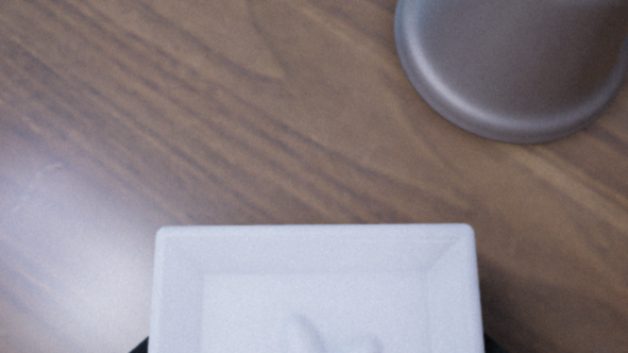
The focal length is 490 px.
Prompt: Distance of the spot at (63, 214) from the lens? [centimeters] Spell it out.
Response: fifteen centimetres

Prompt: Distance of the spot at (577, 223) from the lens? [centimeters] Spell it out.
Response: fifteen centimetres

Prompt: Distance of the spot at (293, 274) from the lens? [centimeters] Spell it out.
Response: eight centimetres

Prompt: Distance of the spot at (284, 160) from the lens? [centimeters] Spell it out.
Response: fifteen centimetres

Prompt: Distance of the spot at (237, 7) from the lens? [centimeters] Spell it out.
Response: seventeen centimetres

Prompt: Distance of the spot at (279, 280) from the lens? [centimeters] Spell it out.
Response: eight centimetres

